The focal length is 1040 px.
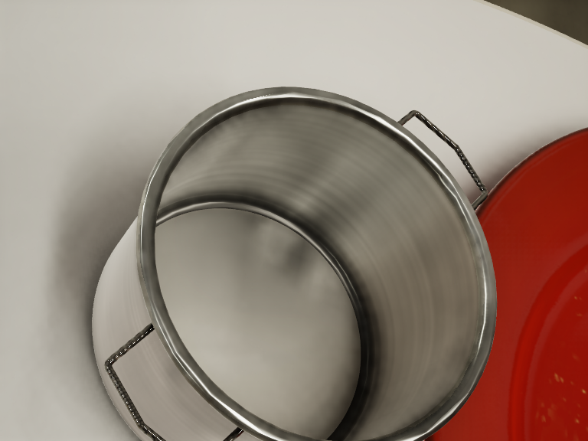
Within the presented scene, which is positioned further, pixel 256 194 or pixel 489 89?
pixel 489 89

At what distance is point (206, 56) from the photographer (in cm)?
34.9

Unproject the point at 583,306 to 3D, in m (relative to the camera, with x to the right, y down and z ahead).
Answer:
(0.103, 0.031, 0.370)

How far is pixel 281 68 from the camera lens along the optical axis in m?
0.36

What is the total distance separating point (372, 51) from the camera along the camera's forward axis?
1.243 ft

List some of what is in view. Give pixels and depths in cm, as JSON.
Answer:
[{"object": "metal container", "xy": [275, 271], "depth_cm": 32.6}]

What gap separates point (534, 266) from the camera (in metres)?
0.35

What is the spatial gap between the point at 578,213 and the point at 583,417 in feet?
0.23

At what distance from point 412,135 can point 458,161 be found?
0.314 feet

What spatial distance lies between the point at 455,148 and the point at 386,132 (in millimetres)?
26

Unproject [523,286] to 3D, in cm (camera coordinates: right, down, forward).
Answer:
(7.6, 2.2, 34.5)

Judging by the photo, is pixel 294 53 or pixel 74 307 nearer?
pixel 74 307

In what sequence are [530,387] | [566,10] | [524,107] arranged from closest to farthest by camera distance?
[530,387] < [524,107] < [566,10]

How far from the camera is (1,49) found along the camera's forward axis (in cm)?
31.9

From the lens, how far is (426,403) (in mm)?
269

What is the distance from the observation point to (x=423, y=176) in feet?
0.94

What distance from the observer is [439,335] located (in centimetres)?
29.0

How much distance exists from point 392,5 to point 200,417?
19.9cm
